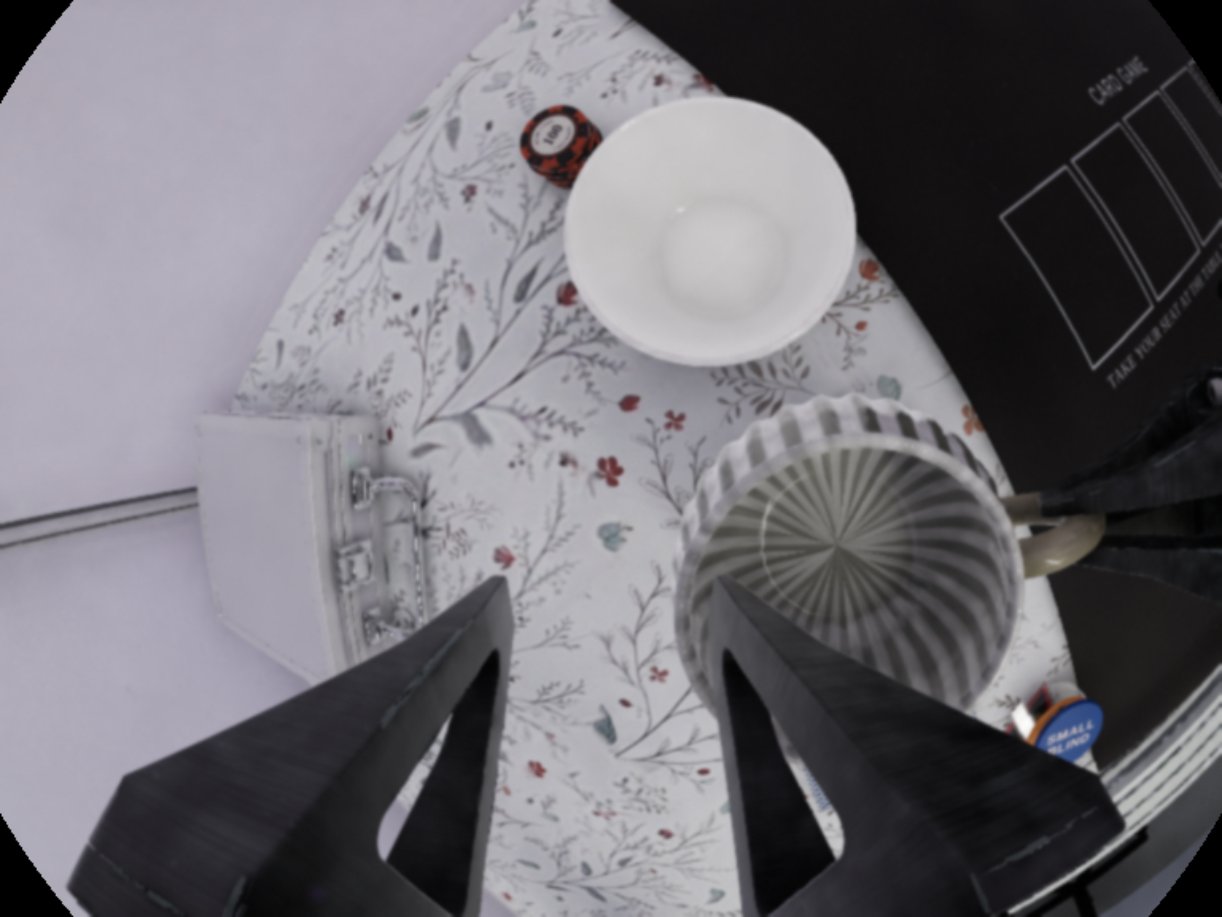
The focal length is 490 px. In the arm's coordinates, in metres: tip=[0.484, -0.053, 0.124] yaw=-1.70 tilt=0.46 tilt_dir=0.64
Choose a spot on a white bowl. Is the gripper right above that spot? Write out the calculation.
White bowl: at (748, 199)
Going straight down, the gripper lands at: (713, 479)
Error right in the picture ≈ 0.020 m
Error up in the picture ≈ 0.144 m
Picture right, in the arm's axes = (cos(yaw), sin(yaw)) = (cos(-1.70), sin(-1.70)) = (-0.129, -0.992)
Picture up, in the arm's axes = (-sin(yaw), cos(yaw)) = (0.992, -0.129)
Move = error right * picture right + error up * picture up = 0.020 * (-0.129, -0.992) + 0.144 * (0.992, -0.129) = (0.140, -0.038) m
Goal = tip + move = (0.484, -0.053) + (0.140, -0.038) = (0.624, -0.091) m
Distance to move = sqrt(0.140^2 + (-0.038)^2) = 0.145 m
Lined up (within 0.02 m)? 0.145 >= 0.02, so no
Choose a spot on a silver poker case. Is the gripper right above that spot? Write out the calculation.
Silver poker case: at (304, 577)
Going straight down, the gripper lands at: (713, 479)
Error right in the picture ≈ -0.252 m
Error up in the picture ≈ -0.073 m
Picture right, in the arm's axes = (cos(yaw), sin(yaw)) = (cos(-1.70), sin(-1.70)) = (-0.129, -0.992)
Picture up, in the arm's axes = (-sin(yaw), cos(yaw)) = (0.992, -0.129)
Move = error right * picture right + error up * picture up = -0.252 * (-0.129, -0.992) + (-0.073) * (0.992, -0.129) = (-0.040, 0.259) m
Goal = tip + move = (0.484, -0.053) + (-0.040, 0.259) = (0.444, 0.206) m
Distance to move = sqrt((-0.040)^2 + 0.259^2) = 0.262 m
Lined up (within 0.02 m)? 0.262 >= 0.02, so no
